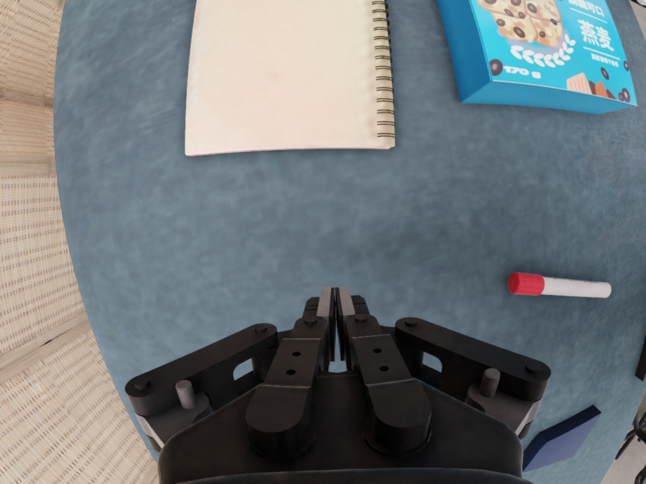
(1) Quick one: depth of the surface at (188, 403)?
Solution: I'd say 7.3cm.
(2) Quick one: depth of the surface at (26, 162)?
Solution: I'd say 52.0cm.
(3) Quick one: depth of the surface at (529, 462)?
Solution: I'd say 23.1cm.
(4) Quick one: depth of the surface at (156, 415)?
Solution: I'd say 6.8cm.
